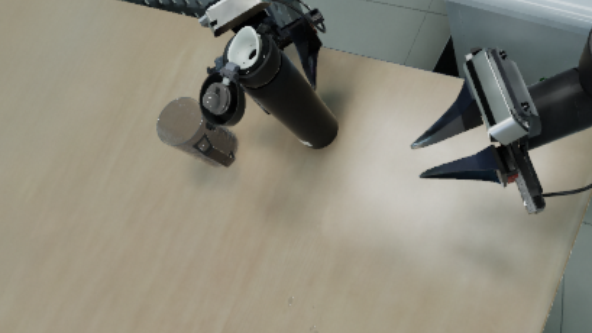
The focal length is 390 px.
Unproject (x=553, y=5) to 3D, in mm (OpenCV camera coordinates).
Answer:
(415, -257, 593)

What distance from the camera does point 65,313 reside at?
0.711 m

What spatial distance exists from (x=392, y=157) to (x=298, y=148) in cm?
15.4

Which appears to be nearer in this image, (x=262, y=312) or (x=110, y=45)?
(x=262, y=312)

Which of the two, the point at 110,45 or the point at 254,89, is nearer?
the point at 254,89

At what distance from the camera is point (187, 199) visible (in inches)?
27.24

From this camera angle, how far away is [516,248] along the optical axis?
454 millimetres

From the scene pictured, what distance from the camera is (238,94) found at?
444 mm

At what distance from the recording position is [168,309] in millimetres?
634

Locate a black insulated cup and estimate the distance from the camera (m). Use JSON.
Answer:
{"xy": [304, 119], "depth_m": 0.540}

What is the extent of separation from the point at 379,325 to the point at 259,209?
0.845ft

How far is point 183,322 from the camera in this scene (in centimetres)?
61.5

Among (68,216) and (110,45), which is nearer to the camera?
(68,216)

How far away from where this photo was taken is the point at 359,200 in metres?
0.566

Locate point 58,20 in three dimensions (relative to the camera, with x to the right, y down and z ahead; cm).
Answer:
(-48.8, -30.0, 99.1)

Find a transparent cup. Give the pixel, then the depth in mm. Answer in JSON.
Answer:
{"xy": [178, 117], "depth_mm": 661}

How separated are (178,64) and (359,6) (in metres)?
1.062

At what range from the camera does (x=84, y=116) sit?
85.7 cm

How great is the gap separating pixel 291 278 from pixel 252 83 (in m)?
0.279
